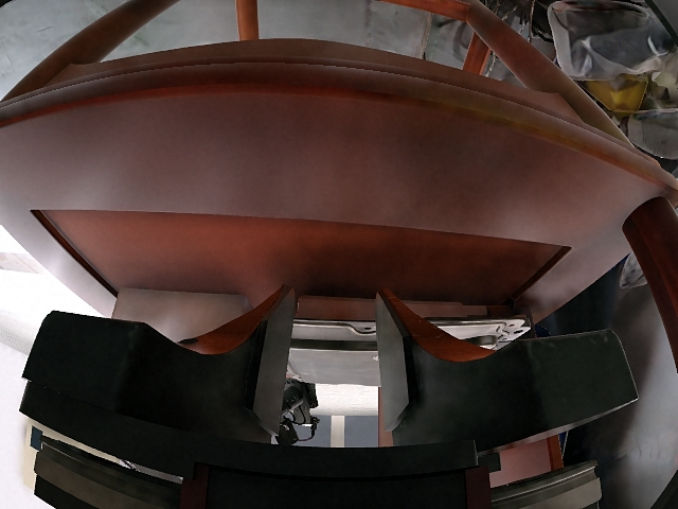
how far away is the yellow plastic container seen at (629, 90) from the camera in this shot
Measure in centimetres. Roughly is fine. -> 29 centimeters
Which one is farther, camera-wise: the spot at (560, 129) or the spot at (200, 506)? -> the spot at (560, 129)
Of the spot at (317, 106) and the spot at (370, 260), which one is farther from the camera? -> the spot at (370, 260)
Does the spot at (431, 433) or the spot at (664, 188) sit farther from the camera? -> the spot at (664, 188)
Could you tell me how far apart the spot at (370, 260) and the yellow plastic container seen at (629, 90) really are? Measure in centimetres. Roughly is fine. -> 52 centimeters
